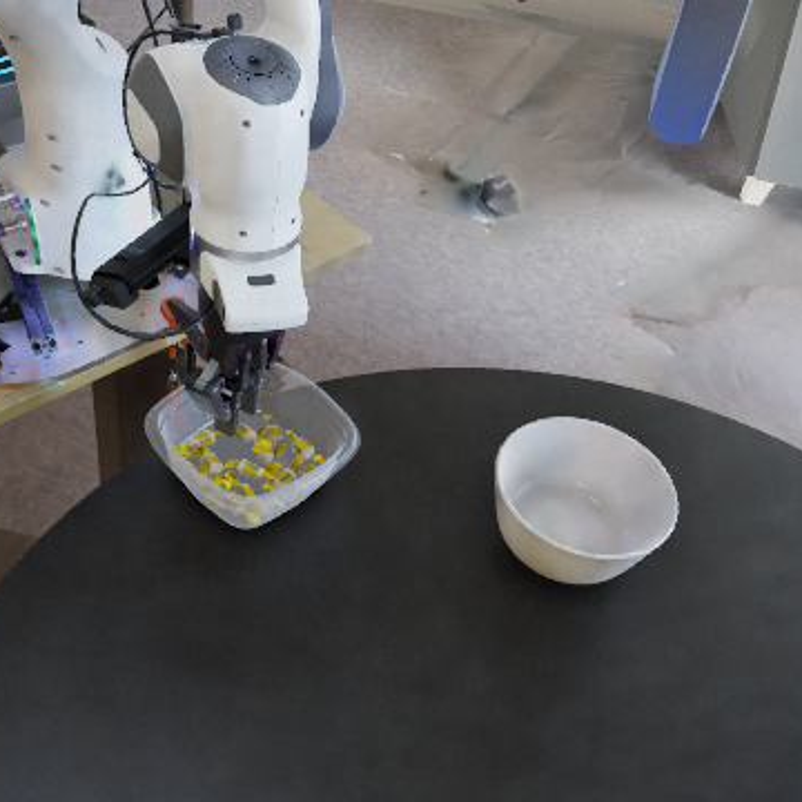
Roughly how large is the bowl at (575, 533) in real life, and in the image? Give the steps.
True span ~ 16.3 cm
Edges: (497, 500), (676, 500)
Apparent span = 676 - 497 = 179 px
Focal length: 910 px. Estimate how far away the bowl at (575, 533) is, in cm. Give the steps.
Distance = focal length * true span / apparent span = 910 * 16.3 / 179 = 82.9 cm
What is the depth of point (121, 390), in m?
1.083
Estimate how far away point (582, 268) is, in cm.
245.1
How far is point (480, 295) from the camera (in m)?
2.324
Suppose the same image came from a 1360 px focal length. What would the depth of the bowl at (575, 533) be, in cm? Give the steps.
Distance = focal length * true span / apparent span = 1360 * 16.3 / 179 = 123.8 cm
